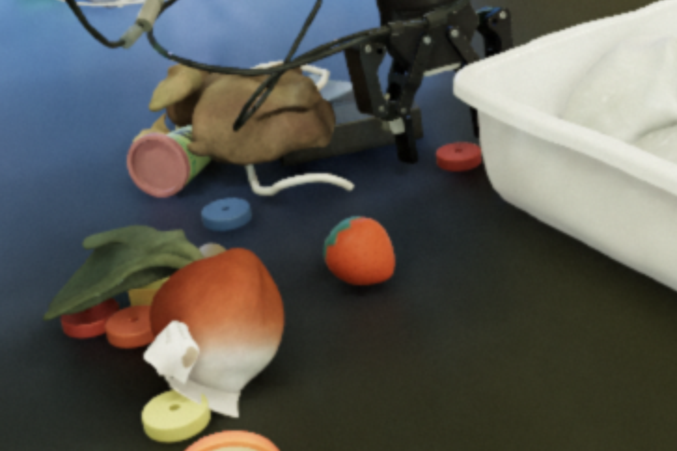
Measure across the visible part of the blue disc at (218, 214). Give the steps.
Real size ≈ 3.7 cm
Opposite edges: (201, 214), (251, 214)
Size in pixels = 251 − 201 = 50 px
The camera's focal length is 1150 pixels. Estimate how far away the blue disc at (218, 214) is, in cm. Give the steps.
Distance = focal length × real size ÷ size in pixels = 1150 × 3.7 ÷ 50 = 85.1 cm
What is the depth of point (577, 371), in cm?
67.0
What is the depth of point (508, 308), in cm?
73.9
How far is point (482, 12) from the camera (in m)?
0.93
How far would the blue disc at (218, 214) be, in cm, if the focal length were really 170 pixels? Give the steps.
Distance = focal length × real size ÷ size in pixels = 170 × 3.7 ÷ 50 = 12.6 cm
